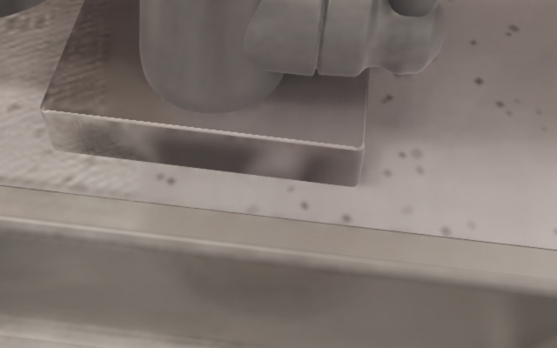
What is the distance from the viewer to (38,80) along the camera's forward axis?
0.630 feet

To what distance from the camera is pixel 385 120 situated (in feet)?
0.619

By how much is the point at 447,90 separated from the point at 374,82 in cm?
2.4

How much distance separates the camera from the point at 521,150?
0.184 meters

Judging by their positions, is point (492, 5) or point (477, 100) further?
point (492, 5)

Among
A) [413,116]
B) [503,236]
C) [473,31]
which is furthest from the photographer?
[473,31]

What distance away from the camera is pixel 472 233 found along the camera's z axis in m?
0.169

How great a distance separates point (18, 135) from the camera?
0.181 meters

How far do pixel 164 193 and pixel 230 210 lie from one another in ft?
0.065

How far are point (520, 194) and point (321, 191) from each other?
59 mm

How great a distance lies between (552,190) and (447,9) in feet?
0.257

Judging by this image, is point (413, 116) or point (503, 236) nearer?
point (503, 236)

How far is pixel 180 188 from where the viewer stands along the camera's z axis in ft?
0.568

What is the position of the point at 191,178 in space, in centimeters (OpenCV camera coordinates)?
(-2.6, 0.1, 17.5)

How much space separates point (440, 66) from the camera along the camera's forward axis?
201 millimetres

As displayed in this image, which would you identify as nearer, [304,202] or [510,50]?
[304,202]

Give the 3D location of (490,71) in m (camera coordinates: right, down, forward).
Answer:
(0.072, -0.035, 0.201)

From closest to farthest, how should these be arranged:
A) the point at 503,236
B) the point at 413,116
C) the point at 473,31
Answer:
the point at 503,236, the point at 413,116, the point at 473,31

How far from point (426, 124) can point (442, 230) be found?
0.037 metres

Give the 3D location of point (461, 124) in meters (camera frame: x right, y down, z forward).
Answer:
(0.058, -0.016, 0.189)

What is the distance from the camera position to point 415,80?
0.649ft

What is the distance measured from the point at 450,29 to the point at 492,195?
0.068 m

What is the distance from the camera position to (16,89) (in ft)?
0.623
